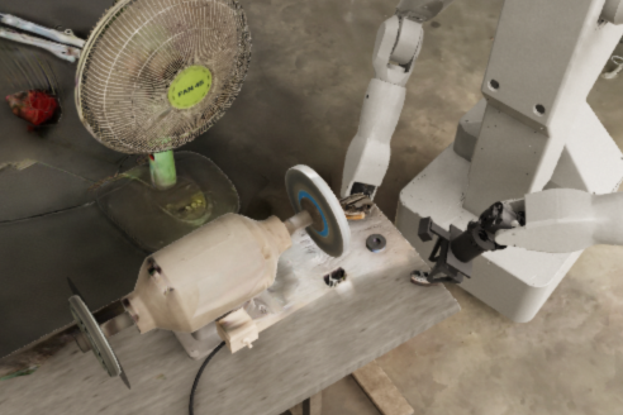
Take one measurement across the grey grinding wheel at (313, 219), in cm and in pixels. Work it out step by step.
Actual span ≈ 20.5 cm
Endpoints: (288, 168), (332, 256)
Span in pixels = √((332 − 288)² + (256 − 168)²) = 98 px
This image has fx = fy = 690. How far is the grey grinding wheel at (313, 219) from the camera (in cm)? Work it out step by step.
Depth = focal length × actual span ÷ span in pixels = 690 × 20.5 ÷ 98 = 144.3 cm
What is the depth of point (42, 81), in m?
2.48
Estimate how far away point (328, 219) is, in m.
1.35
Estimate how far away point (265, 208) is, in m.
2.22
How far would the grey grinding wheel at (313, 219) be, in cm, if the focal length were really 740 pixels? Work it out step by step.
Depth = focal length × actual span ÷ span in pixels = 740 × 20.5 ÷ 98 = 154.8 cm
